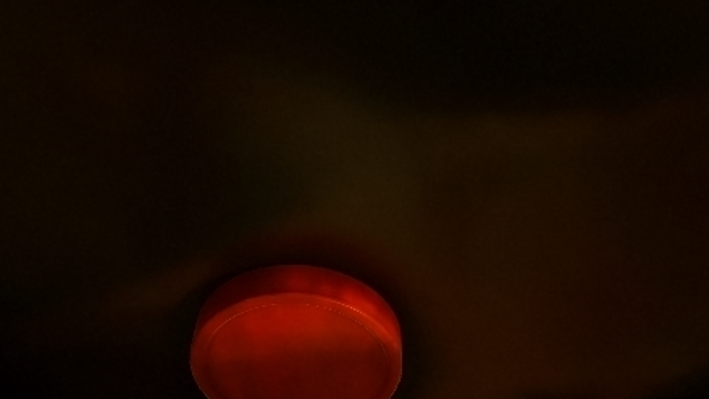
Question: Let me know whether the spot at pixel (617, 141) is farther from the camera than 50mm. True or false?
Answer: true

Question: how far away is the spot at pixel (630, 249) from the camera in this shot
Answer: 114mm

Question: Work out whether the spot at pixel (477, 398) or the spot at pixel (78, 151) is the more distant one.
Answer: the spot at pixel (477, 398)

